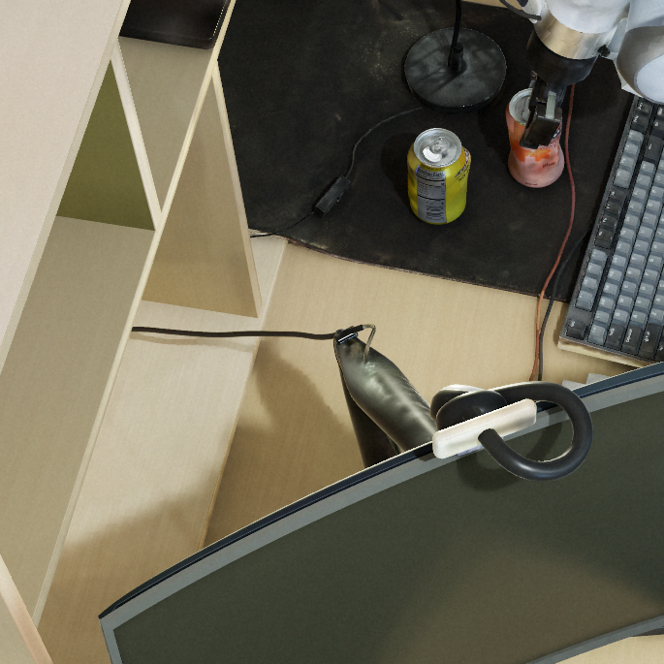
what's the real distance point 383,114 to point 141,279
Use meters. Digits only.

0.74

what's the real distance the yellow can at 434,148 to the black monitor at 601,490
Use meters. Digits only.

0.65

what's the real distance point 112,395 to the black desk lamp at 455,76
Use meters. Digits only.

0.57

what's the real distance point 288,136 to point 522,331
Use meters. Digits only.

0.37

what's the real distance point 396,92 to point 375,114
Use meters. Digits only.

0.04

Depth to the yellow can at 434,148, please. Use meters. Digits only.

2.37

